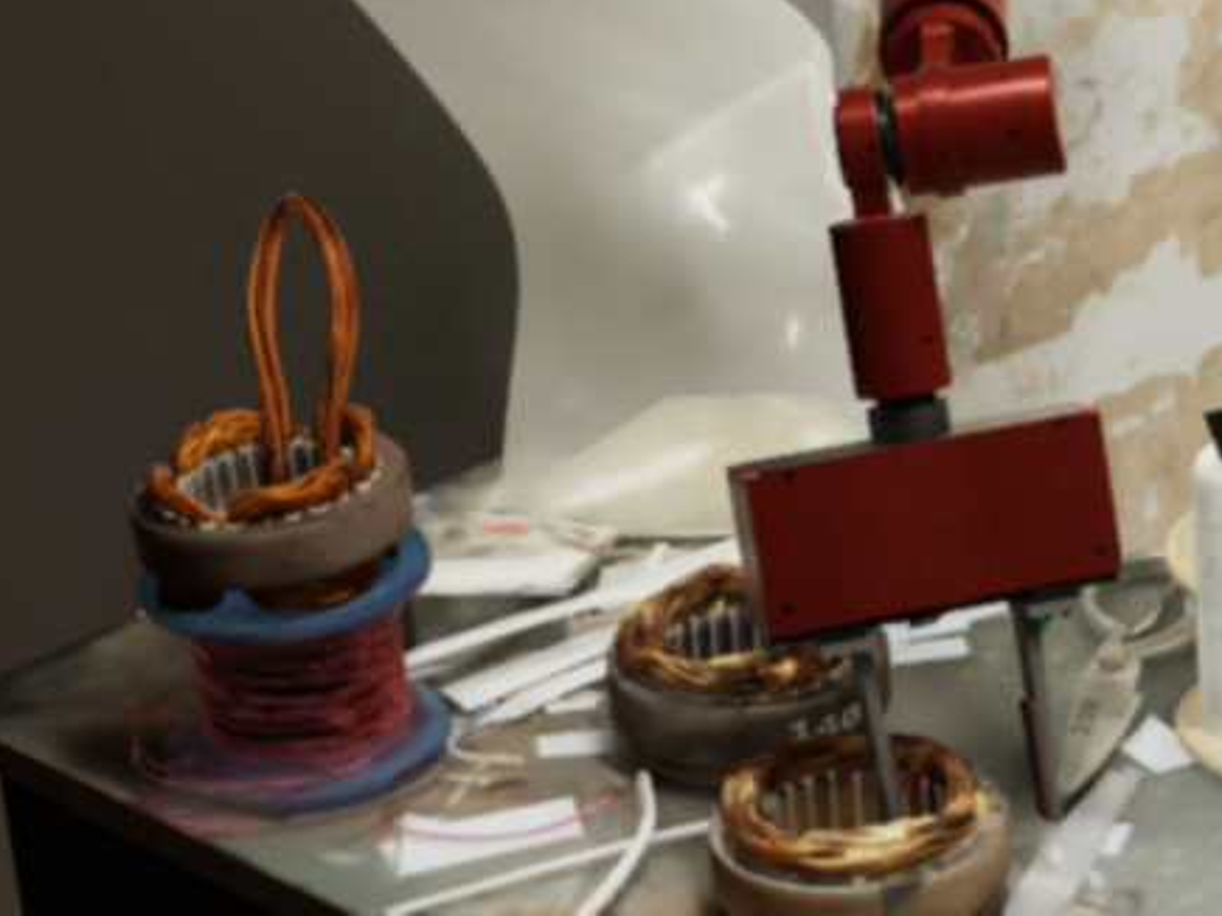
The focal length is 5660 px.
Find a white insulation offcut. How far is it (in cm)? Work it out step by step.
Pixel: (422, 847)
Edge pixels: (399, 854), (556, 841)
Apparent span = sqrt((556 - 399)^2 + (854 - 841)^2) = 158 px
Physical span ≈ 7.4 cm
Distance = focal length * physical span / apparent span = 5660 * 7.4 / 158 = 265.1 cm
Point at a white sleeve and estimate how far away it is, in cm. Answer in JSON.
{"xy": [602, 900], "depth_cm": 255.7}
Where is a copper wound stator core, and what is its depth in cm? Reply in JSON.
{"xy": [282, 524], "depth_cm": 264.4}
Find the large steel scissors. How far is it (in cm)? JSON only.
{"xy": [1116, 670], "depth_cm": 271.0}
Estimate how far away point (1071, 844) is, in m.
2.58
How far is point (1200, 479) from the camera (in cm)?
224.9
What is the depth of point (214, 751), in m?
2.73
